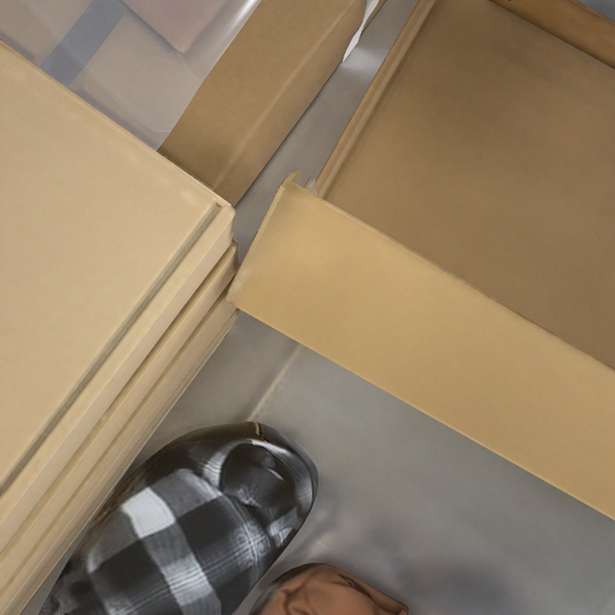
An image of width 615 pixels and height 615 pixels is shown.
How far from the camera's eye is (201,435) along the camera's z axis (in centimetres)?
110.3

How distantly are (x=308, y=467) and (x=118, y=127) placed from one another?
20.74 inches

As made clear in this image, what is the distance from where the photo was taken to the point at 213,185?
96.7cm

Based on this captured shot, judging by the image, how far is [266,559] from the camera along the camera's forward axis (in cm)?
107.6

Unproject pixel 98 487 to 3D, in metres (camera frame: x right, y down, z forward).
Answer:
(-0.127, 0.109, 0.881)

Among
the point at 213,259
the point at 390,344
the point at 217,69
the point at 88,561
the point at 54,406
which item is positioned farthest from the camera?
the point at 88,561

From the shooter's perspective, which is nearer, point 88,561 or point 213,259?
point 213,259

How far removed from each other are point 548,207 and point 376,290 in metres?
0.488

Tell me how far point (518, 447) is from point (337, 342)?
0.346 feet

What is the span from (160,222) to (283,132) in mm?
508

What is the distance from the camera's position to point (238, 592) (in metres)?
1.063

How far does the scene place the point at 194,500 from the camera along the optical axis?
41.71 inches

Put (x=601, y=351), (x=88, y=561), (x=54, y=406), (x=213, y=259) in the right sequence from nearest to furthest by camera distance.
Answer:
(x=54, y=406) → (x=213, y=259) → (x=88, y=561) → (x=601, y=351)

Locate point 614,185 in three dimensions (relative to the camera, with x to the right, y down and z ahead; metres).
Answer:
(0.247, -0.098, 1.168)

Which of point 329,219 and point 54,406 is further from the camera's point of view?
point 329,219

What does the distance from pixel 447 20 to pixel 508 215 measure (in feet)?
0.546

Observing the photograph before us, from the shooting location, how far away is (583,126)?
1.173 m

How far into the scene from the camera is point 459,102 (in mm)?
1170

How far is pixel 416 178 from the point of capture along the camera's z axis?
1.160 m

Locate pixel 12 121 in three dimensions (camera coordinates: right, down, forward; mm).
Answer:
(-128, -81, 629)

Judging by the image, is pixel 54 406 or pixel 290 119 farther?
pixel 290 119

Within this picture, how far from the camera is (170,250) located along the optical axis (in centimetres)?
62.7

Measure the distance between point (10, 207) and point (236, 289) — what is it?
148 millimetres
